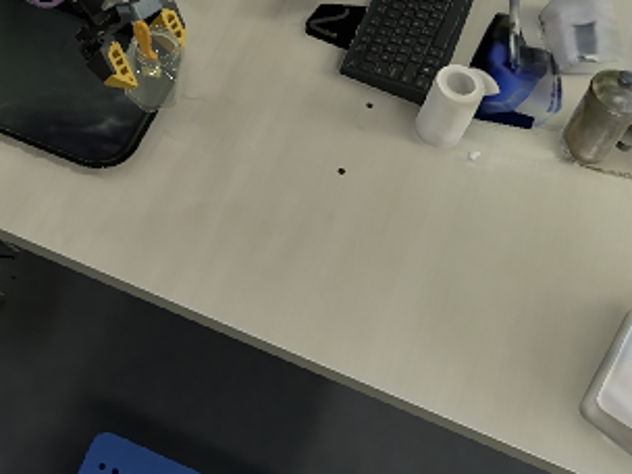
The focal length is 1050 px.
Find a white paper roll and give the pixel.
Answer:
[462, 94]

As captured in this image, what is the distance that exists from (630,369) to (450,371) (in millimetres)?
210

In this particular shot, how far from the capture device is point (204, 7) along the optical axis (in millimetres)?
1533

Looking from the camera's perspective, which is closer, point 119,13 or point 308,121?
point 119,13

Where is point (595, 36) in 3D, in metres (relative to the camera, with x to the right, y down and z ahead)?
(0.412, -0.297, 1.582)

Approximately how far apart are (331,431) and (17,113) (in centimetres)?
93.6

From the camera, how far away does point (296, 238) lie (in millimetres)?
1351

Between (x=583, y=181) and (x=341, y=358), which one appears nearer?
(x=341, y=358)

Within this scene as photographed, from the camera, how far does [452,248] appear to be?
1389mm

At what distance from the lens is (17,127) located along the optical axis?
1354 millimetres

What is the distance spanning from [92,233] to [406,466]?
0.942m

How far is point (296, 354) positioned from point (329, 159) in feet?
0.976

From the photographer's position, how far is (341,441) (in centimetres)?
200.5

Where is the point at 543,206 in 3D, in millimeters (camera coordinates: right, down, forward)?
(307, -41, 1453)

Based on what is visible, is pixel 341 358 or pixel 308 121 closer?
pixel 341 358

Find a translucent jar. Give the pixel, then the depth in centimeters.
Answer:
(163, 77), 128.4 centimeters

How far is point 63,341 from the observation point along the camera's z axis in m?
1.999

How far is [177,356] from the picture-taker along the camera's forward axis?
2030 millimetres

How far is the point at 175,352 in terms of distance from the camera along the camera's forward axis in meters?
2.033
